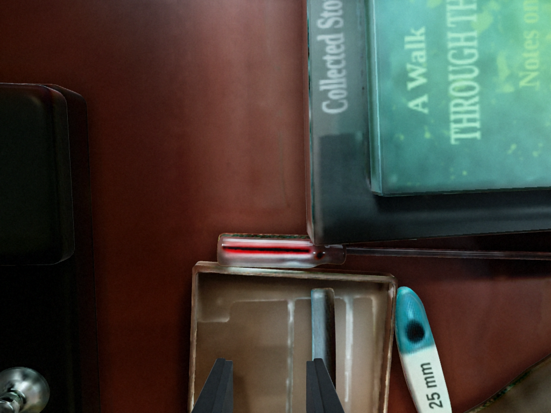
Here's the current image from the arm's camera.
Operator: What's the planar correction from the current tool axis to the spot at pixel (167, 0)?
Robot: left by 4.5 centimeters / up by 16.8 centimeters
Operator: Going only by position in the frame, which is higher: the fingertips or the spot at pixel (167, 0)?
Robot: the spot at pixel (167, 0)
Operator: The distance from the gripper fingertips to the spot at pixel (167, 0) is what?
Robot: ~17.5 centimeters
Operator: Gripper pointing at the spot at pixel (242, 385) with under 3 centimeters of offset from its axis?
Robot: yes
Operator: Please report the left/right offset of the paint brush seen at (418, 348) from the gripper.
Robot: right by 6.8 centimeters
